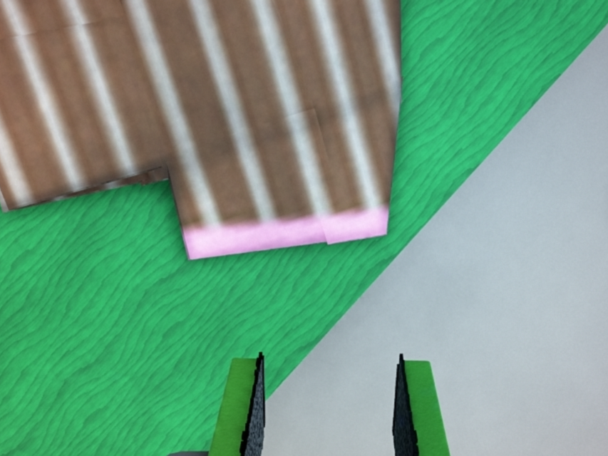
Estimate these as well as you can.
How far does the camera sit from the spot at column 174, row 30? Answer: Approximately 30.6 cm.
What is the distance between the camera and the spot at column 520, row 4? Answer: I'd estimate 33.3 cm.
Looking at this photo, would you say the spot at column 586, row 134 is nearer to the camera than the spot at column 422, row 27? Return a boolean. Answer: False
